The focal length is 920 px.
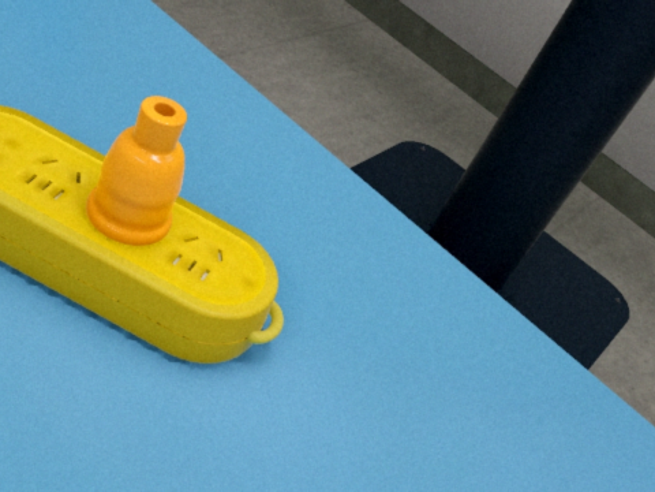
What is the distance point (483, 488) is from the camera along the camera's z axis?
1.253ft

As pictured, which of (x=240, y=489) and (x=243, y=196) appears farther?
(x=243, y=196)

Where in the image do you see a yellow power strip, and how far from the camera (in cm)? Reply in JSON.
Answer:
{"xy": [213, 290], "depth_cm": 36.0}

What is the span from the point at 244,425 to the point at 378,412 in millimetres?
63

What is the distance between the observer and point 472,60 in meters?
2.591

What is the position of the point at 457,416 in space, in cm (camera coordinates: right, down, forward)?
(5.7, 7.5, 40.7)

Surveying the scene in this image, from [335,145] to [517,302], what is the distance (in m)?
0.767

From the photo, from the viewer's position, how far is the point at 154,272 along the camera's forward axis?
1.163ft

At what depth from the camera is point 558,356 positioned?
467mm

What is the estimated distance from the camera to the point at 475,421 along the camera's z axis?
0.409 meters

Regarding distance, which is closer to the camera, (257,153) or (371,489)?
(371,489)

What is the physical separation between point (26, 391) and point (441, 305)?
0.694 ft

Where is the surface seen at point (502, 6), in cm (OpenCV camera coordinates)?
(47.2, -64.5, 249.5)

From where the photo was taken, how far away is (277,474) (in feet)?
1.135

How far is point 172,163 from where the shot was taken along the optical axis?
345mm

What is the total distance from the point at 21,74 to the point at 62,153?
0.335 ft

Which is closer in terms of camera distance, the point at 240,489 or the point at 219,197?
the point at 240,489

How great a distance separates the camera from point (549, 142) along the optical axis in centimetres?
131.3
